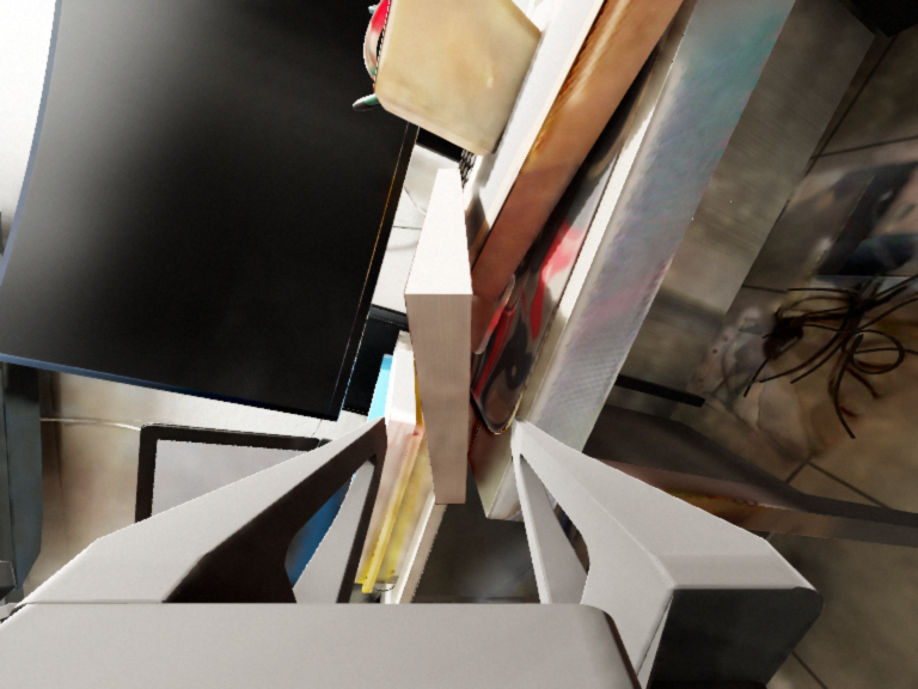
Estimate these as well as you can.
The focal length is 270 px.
**Question:** is the blue book at x=377, y=408 more right than the gripper fingers
(yes/no)
**Answer:** no

**Question:** Where does the beige pen holder at x=448, y=78 lie vertically with respect to the gripper's line of approach, according to the wrist camera? Use cm.
**Answer:** up: 18.5 cm

**Question:** Gripper pointing at the spot at pixel x=446, y=203 with under 4 cm of offset from its axis? (yes/no)
**Answer:** no

**Question:** Is the spot at pixel x=178, y=187 to your left, gripper-wise? (yes/no)
**Answer:** yes

**Question:** What left/right and up/down correction puts the spot at pixel x=461, y=108 dead ahead of the jaws? Use cm.
**Answer:** right: 0.6 cm, then up: 16.9 cm

